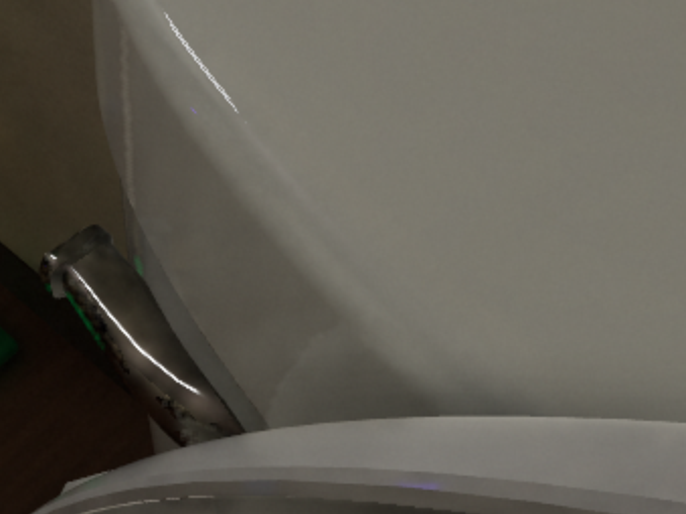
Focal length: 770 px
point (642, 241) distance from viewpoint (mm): 85
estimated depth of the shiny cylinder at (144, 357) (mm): 133
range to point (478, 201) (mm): 86
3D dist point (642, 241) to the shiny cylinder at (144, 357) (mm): 83
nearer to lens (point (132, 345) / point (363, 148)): point (363, 148)
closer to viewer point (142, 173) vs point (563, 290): point (563, 290)
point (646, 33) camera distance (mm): 105
